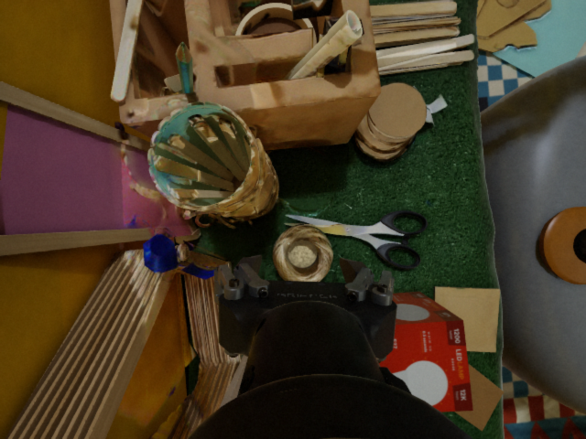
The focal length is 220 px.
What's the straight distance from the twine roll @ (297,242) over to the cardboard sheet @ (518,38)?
About 76.6 cm apart.
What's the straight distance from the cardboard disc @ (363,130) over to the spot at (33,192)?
About 26.1 cm apart.
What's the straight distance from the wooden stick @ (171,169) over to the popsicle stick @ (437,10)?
About 32.7 cm apart.
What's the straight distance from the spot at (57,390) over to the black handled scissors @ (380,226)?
About 27.4 cm apart.
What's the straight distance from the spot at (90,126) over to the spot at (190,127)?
About 6.6 cm apart.
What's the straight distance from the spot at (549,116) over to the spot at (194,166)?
About 44.1 cm apart.
